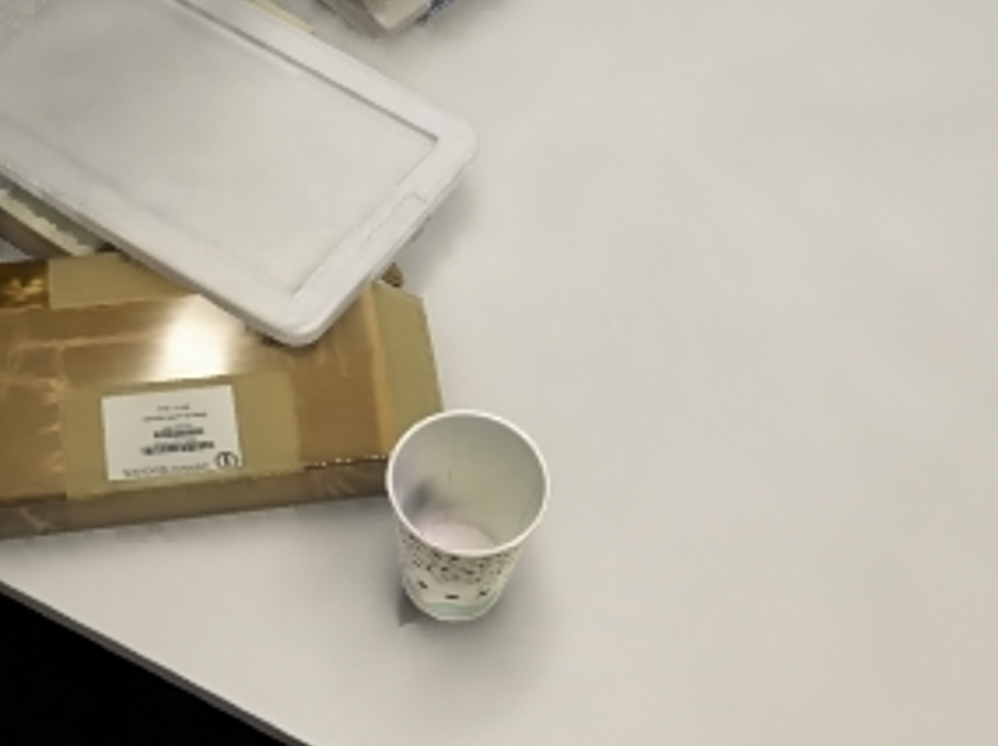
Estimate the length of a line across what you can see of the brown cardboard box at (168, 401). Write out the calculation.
Physical span ~ 14.8 cm
Opposite edges: (156, 270), (179, 518)
Apparent span = sqrt((179 - 156)**2 + (518 - 270)**2) = 249 px
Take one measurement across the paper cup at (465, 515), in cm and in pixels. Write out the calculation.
Physical span ~ 8.3 cm
Opposite edges: (389, 473), (521, 547)
Apparent span = sqrt((521 - 389)**2 + (547 - 473)**2) = 151 px
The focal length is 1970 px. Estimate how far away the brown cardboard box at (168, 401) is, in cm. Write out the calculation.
Depth = focal length * physical span / apparent span = 1970 * 14.8 / 249 = 117.1 cm
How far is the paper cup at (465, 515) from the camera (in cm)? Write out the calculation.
Depth = focal length * physical span / apparent span = 1970 * 8.3 / 151 = 108.3 cm
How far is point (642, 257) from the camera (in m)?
1.289
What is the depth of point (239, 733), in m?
1.813
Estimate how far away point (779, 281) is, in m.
1.280
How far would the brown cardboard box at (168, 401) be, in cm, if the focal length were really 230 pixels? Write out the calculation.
Depth = focal length * physical span / apparent span = 230 * 14.8 / 249 = 13.7 cm
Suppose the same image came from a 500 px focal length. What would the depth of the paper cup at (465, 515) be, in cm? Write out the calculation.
Depth = focal length * physical span / apparent span = 500 * 8.3 / 151 = 27.5 cm
